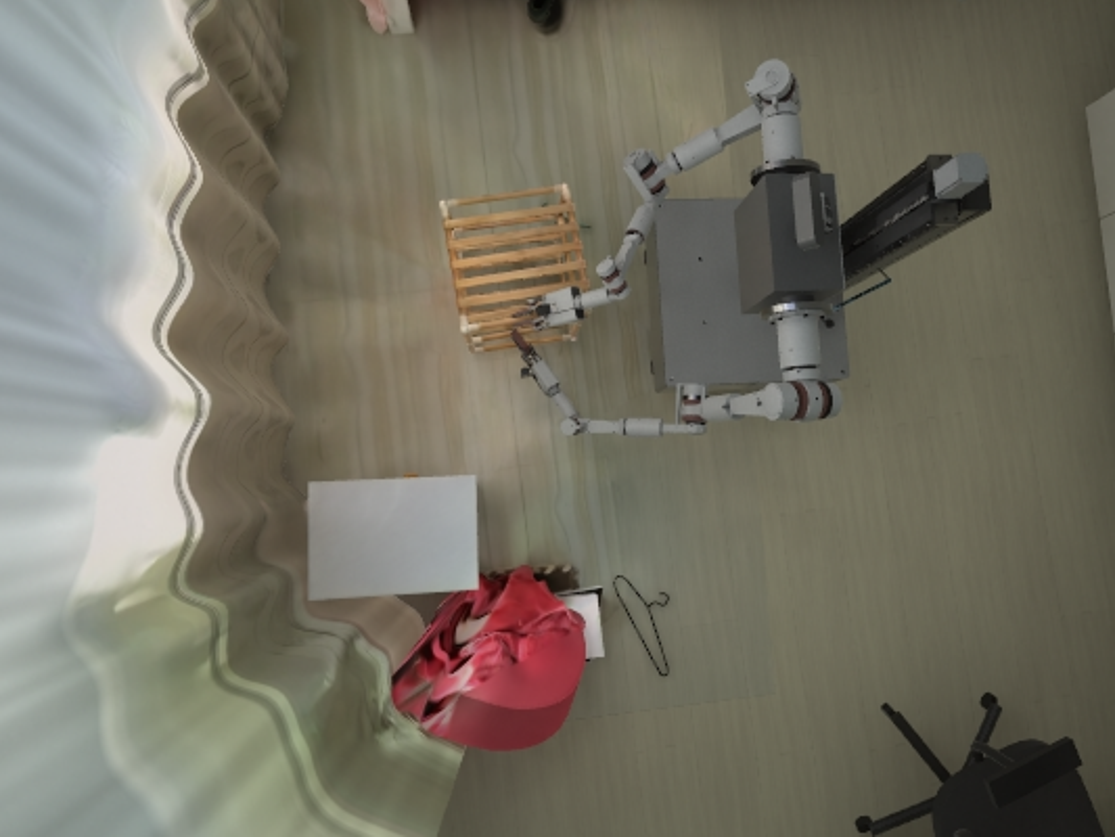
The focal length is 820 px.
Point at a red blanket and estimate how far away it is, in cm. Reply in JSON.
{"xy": [492, 685], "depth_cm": 221.3}
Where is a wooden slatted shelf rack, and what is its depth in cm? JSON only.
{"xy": [461, 285], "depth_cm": 208.3}
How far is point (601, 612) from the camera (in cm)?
263.3
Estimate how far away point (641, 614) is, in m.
2.653
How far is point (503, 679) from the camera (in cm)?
224.2
